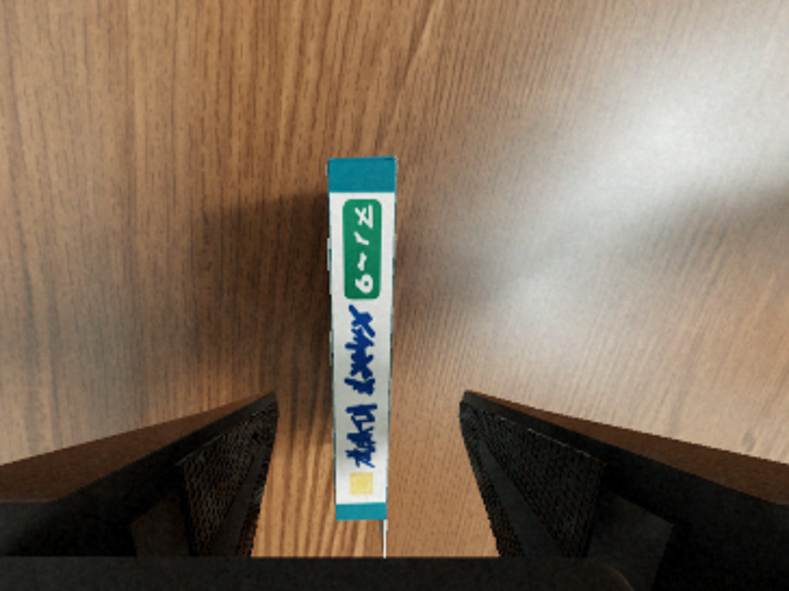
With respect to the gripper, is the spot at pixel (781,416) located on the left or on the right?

right

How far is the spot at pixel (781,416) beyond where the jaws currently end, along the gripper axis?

3.6 in

